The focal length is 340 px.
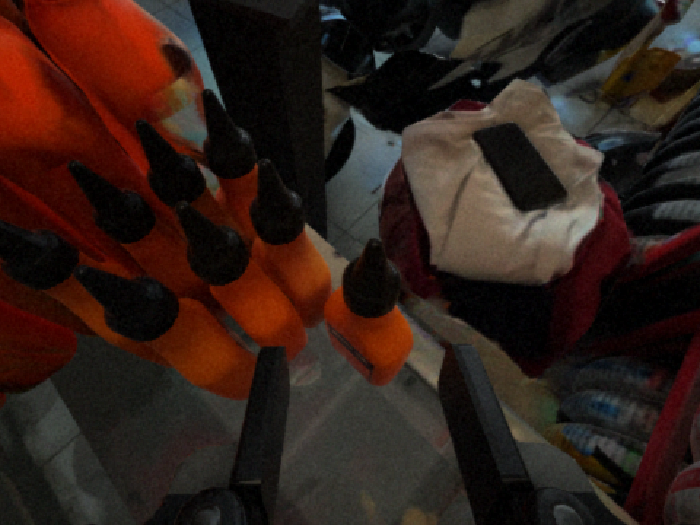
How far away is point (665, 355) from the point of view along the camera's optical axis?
38.94 inches

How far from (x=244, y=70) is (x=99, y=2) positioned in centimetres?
37.5

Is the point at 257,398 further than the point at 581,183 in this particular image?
No

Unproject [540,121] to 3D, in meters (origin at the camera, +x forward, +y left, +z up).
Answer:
(0.557, -0.301, 0.225)

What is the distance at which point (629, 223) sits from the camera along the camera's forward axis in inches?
36.92

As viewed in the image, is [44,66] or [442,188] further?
[442,188]

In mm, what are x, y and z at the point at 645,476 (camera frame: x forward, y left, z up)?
(499, -414, -301)

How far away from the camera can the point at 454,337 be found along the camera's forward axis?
58.2cm

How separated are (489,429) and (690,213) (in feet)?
3.579

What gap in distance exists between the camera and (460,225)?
480 millimetres

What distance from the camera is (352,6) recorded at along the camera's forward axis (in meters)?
1.023

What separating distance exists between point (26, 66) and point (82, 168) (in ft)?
0.217

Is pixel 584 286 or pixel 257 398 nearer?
pixel 257 398

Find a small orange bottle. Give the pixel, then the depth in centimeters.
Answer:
[152,324], 13.5 centimeters

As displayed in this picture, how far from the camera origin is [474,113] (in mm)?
552

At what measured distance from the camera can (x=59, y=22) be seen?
0.531 feet

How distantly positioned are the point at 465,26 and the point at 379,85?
0.322 meters

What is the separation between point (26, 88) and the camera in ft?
0.471

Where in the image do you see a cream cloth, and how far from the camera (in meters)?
(435, 174), 0.517 meters
